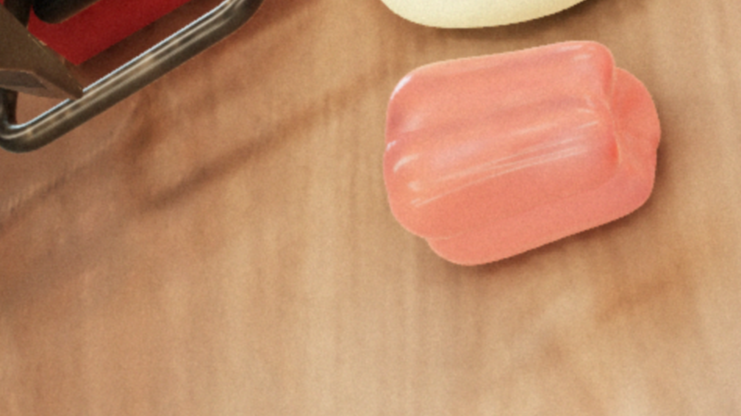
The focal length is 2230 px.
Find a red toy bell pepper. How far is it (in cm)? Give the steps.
Location: (505, 116)
Edges: (383, 174), (659, 131)
Apparent span = √((659 − 383)² + (174 − 131)²) = 279 px
Physical span ≈ 6.6 cm
Depth = focal length × physical span / apparent span = 2230 × 6.6 / 279 = 52.8 cm
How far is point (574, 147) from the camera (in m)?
0.506
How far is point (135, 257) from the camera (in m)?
0.635
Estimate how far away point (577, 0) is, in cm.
56.3
